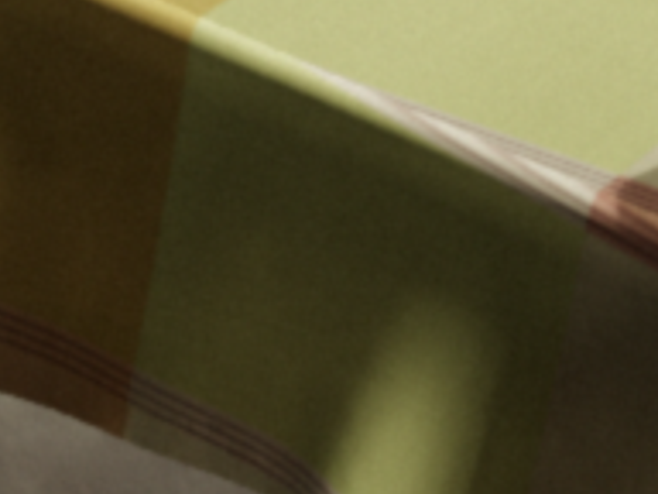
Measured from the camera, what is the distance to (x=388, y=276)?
8.114ft

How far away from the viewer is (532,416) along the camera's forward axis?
2.46 meters

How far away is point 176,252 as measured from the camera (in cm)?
252.8

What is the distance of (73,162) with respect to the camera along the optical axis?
2541 mm

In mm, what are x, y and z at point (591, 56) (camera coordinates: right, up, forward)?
(96, 70, 2491)

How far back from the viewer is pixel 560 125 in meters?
2.45

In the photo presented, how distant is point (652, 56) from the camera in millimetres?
2495

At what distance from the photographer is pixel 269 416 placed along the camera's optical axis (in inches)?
99.74

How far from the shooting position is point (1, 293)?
257.6 cm

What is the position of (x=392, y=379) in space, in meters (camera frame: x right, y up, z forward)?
(0.023, -0.048, 2.485)

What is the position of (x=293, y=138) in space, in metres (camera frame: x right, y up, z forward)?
(-0.013, 0.039, 2.477)

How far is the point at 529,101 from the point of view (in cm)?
245.9
